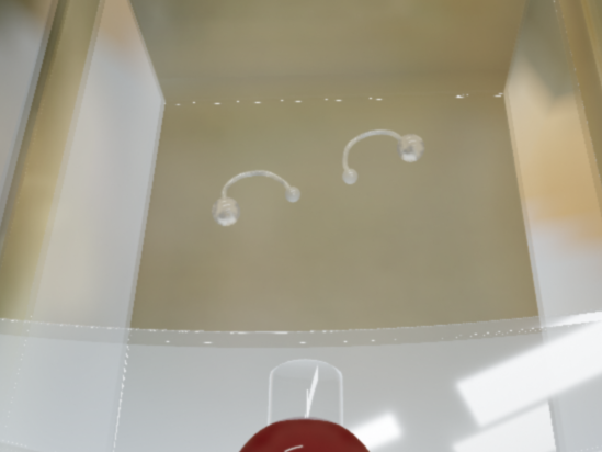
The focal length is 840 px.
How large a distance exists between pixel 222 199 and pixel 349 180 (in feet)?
0.073

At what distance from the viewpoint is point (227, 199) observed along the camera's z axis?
0.469 ft

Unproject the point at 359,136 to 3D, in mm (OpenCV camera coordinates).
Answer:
(11, -16, 153)

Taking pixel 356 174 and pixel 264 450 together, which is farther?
pixel 356 174

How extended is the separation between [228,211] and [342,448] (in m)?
0.063

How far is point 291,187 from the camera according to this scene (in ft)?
0.479

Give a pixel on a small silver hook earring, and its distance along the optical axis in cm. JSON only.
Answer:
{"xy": [415, 148], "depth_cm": 14.7}

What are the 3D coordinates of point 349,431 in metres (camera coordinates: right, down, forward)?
(0.005, 0.022, 0.090)

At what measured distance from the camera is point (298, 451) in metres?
0.084

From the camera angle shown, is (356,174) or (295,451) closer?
(295,451)

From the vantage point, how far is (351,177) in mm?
146

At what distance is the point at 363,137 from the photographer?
0.153 metres

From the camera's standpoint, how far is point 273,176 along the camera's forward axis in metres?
0.149

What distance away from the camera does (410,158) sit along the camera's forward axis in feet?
0.484

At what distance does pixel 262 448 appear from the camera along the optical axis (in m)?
0.086
